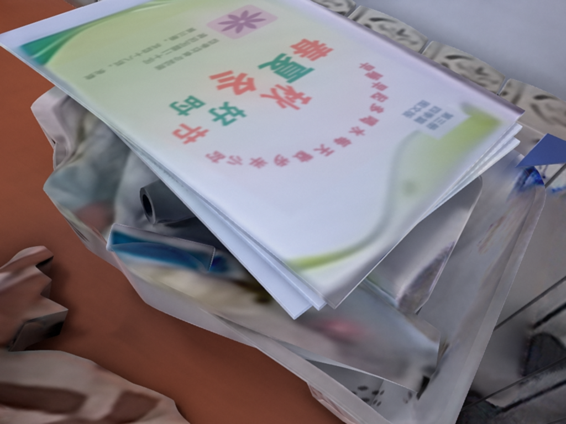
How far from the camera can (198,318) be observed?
0.996ft

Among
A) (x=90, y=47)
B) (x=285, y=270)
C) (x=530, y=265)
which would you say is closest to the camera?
(x=285, y=270)

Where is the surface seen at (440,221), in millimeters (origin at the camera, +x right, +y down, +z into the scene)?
(105, 6, 323)

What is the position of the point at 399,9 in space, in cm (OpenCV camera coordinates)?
(12.4, -21.7, 51.6)

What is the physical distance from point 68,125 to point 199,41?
0.105m

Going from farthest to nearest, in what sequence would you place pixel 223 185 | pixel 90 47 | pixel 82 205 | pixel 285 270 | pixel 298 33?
pixel 298 33 > pixel 90 47 > pixel 82 205 > pixel 223 185 > pixel 285 270

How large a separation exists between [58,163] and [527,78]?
0.445 meters

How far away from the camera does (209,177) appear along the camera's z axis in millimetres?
245

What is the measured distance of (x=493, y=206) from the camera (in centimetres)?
40.3

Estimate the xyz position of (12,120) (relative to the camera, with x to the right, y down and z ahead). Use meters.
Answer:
(-0.259, -0.088, 0.463)

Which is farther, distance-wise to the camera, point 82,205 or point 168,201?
point 82,205

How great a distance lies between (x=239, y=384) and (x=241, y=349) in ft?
0.085

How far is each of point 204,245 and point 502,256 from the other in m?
0.209

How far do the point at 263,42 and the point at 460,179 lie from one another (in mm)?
164

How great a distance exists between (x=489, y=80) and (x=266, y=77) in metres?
0.251

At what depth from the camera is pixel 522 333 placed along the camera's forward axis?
24.10 inches

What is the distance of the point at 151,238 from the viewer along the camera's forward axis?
11.04 inches

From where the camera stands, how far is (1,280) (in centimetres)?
33.4

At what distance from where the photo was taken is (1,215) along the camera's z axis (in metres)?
0.405

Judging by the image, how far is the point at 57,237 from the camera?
0.401m

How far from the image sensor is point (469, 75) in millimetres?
449

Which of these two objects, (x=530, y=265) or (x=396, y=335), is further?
(x=530, y=265)

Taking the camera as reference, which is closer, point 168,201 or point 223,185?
point 223,185
